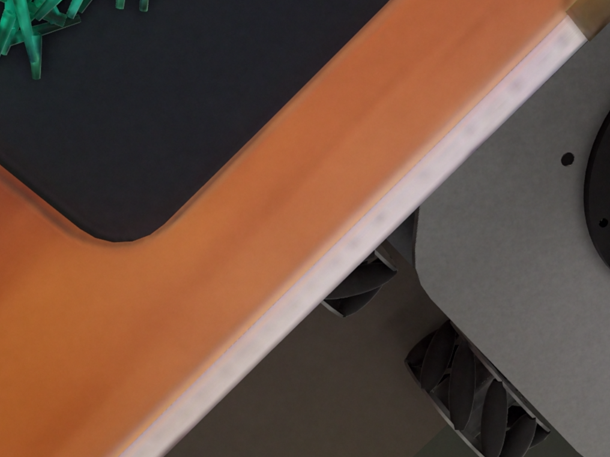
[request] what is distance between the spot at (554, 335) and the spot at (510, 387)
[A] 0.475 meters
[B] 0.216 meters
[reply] [B]
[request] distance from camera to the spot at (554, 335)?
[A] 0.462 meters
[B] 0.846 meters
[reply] [B]
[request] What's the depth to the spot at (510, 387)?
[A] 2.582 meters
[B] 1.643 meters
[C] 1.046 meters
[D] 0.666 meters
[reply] [C]
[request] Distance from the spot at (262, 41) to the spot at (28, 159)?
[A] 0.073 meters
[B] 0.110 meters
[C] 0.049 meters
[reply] [A]
